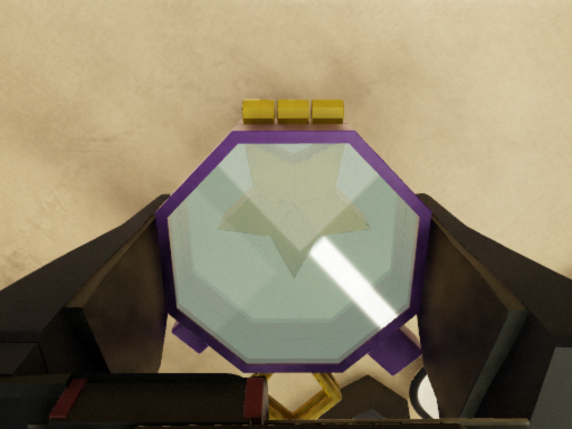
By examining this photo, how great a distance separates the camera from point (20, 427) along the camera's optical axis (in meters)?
0.072

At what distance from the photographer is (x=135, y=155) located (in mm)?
197

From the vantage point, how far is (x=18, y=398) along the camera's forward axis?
0.227 feet

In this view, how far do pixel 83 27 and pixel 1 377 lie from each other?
14.2 cm

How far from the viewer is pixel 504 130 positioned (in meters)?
0.176

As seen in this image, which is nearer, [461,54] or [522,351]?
[522,351]

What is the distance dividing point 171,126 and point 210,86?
27mm

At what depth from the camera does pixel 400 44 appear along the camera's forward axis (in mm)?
160

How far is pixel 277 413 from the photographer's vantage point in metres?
0.159

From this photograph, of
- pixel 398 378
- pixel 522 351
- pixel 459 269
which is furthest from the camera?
pixel 398 378

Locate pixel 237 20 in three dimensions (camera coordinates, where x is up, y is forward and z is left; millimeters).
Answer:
(72, 159, 18)

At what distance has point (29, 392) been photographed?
66 mm

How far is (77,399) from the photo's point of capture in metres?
0.064

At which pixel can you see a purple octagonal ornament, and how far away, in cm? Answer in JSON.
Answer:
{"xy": [279, 267], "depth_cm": 12.8}

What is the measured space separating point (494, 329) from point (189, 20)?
0.145 metres

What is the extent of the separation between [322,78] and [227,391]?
0.134 meters

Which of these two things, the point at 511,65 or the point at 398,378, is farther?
the point at 398,378

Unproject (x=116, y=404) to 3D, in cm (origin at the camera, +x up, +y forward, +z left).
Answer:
(-2.8, 6.3, 2.5)
